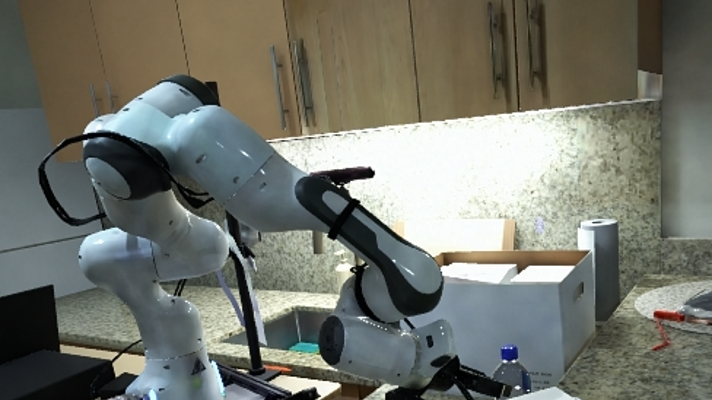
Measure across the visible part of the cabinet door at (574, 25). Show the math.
True size ≈ 27.7 cm
Edge pixels: (516, 25), (637, 25)
Size in pixels = 637 − 516 = 121 px
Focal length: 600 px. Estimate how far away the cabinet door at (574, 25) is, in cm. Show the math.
Depth = focal length × true size / size in pixels = 600 × 27.7 / 121 = 137.4 cm
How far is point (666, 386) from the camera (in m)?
1.01
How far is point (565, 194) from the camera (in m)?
1.79
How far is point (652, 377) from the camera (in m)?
1.05
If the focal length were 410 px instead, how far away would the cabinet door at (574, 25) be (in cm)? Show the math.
Depth = focal length × true size / size in pixels = 410 × 27.7 / 121 = 93.9 cm
